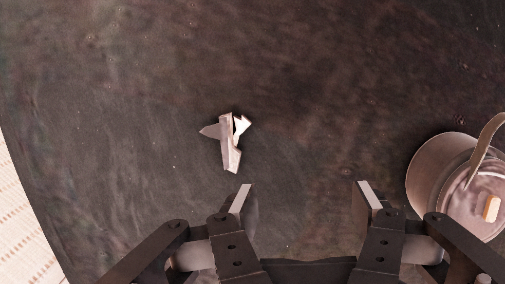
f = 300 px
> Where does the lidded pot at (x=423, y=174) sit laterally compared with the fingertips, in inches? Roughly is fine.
right 4 in
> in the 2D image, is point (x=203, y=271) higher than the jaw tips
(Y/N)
N
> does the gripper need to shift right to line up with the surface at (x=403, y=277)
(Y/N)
Y
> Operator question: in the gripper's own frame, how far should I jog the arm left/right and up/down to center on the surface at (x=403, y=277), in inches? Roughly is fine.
right 5 in, down 6 in
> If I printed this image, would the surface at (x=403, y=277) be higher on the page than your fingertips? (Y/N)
N
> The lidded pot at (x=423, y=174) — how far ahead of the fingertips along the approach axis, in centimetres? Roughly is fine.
approximately 7 cm
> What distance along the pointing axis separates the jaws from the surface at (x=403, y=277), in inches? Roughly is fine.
approximately 4 in
